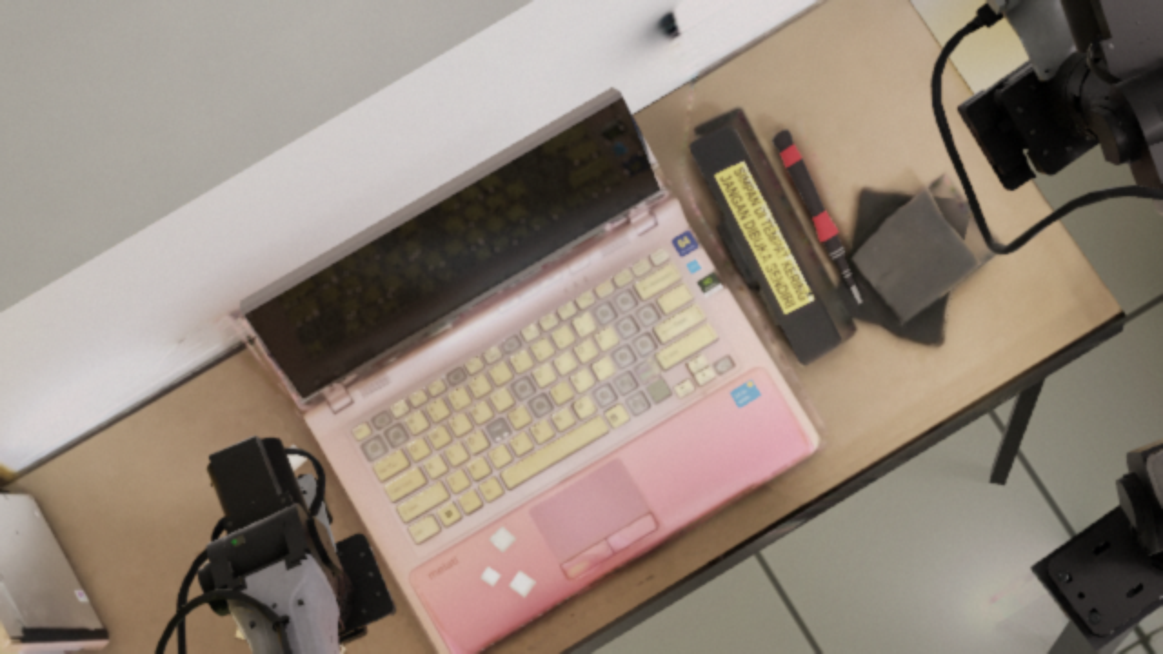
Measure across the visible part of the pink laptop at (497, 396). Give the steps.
True span ≈ 34.3 cm
Opposite edges: (343, 486), (717, 269)
Apparent span = sqrt((717 - 343)^2 + (486 - 269)^2) = 432 px
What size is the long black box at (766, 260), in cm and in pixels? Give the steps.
True span ≈ 20.7 cm
Opposite edges: (704, 136), (817, 359)
Apparent span = sqrt((817 - 704)^2 + (359 - 136)^2) = 250 px
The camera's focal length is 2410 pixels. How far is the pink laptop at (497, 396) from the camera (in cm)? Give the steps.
Depth = focal length * true span / apparent span = 2410 * 34.3 / 432 = 191.3 cm
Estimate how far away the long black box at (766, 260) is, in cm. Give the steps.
Depth = focal length * true span / apparent span = 2410 * 20.7 / 250 = 199.5 cm
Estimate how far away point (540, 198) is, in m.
1.812
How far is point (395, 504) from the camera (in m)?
1.897
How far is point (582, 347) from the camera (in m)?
1.913
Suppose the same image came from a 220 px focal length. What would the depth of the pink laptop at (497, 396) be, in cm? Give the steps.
Depth = focal length * true span / apparent span = 220 * 34.3 / 432 = 17.5 cm
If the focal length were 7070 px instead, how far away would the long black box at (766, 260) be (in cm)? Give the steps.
Depth = focal length * true span / apparent span = 7070 * 20.7 / 250 = 585.4 cm
